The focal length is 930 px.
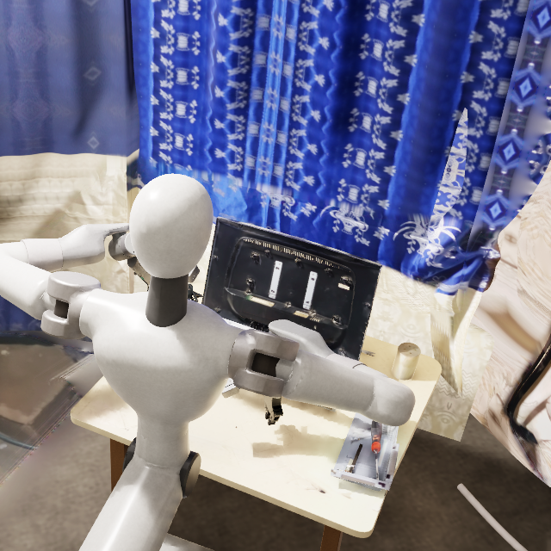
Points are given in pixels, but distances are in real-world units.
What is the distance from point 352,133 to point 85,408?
988mm

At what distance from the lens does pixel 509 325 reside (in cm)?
283.5

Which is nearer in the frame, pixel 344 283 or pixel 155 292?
pixel 155 292

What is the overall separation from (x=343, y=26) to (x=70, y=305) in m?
0.925

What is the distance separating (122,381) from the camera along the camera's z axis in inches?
72.40

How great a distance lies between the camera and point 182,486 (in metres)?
2.036

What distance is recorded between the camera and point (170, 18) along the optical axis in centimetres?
239.6

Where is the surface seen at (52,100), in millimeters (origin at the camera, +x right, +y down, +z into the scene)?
(-606, -477, 2524)

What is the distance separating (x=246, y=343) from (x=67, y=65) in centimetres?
108.1

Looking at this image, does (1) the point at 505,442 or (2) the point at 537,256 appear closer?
(2) the point at 537,256

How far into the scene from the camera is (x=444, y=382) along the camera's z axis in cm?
289.7

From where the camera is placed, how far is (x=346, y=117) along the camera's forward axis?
2.340m

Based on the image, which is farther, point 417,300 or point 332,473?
point 417,300

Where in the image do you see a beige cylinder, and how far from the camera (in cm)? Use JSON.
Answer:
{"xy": [401, 362], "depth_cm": 256.7}

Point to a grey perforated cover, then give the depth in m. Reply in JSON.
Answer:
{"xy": [386, 462], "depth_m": 2.321}

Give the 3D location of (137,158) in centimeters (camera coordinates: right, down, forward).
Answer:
(-40.2, -34.0, 269.8)

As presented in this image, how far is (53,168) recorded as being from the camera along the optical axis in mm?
2650

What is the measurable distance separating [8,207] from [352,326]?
1.061 meters

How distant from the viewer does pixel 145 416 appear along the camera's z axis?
1.942 meters
